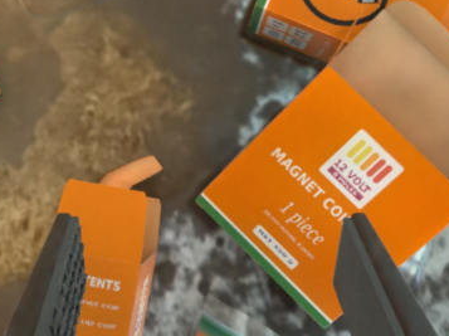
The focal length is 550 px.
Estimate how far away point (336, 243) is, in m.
0.302
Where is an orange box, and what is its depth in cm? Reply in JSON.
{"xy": [356, 132], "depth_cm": 29.2}
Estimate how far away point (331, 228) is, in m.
0.302
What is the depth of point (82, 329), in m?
0.256
